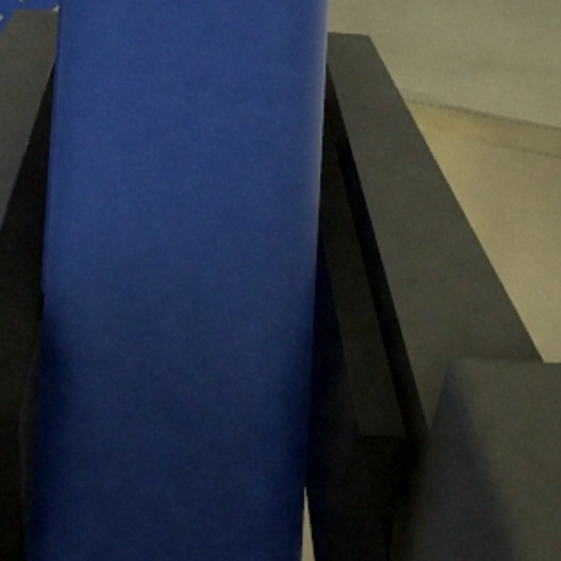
Can you tell how far the spot at column 409, row 151 is from the camera? Tell me briefly.
Answer: The spot at column 409, row 151 has a depth from the camera of 6.2 cm.
Judge whether the spot at column 528, row 489 lies more than 1.5 cm away from the camera.
Answer: yes
The spot at column 368, row 542 is how far from the camera? Tell me briefly.
Answer: In camera coordinates, the spot at column 368, row 542 has a depth of 4.4 cm.
